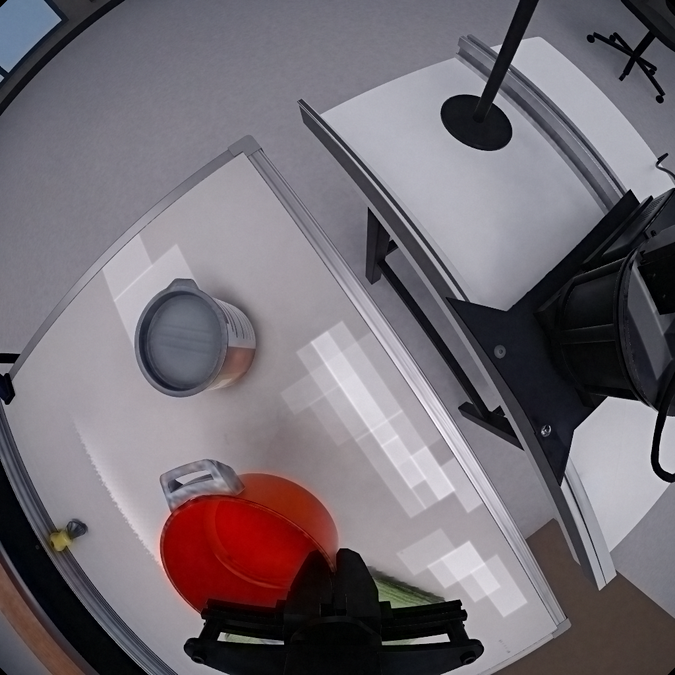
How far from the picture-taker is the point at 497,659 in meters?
0.194

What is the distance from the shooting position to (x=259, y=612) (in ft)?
0.295

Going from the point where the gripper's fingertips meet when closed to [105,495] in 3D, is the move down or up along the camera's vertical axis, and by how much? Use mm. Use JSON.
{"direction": "down", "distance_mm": 44}

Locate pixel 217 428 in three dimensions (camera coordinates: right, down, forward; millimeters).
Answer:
(-91, 70, 231)

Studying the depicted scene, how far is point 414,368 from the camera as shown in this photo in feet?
0.729

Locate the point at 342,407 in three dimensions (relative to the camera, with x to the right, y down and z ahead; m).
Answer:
(0.003, 0.049, 0.225)

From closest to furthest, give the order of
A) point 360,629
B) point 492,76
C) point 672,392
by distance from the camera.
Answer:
point 360,629 < point 672,392 < point 492,76

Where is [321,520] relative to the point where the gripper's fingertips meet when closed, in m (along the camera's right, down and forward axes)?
(-0.006, -0.025, 0.005)

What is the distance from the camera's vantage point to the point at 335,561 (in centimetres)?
11.9

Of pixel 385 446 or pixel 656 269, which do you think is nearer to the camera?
pixel 656 269

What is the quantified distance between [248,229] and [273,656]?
0.846 feet

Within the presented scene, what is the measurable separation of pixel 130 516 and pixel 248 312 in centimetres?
22.9

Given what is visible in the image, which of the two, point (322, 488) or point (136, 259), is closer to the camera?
point (322, 488)

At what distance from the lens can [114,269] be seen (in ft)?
0.812

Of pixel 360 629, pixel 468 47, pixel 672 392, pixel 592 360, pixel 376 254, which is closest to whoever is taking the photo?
pixel 360 629

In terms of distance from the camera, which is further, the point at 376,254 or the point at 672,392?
the point at 376,254

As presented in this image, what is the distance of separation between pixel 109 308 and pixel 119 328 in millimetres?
24

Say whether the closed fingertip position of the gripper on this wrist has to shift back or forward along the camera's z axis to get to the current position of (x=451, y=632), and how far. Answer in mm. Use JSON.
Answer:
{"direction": "back", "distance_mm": 54}

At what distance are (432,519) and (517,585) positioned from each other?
0.410 ft

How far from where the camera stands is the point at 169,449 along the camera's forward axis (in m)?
0.233

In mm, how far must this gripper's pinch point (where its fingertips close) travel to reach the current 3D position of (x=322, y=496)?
92

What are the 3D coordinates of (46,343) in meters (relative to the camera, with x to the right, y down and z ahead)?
(-0.313, 0.007, 0.251)

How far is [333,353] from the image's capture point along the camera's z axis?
228 mm

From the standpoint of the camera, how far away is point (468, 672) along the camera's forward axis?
19.5 centimetres

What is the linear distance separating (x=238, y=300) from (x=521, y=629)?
0.416 meters

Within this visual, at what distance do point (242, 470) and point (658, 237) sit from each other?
0.306 metres

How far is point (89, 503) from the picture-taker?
0.236 meters
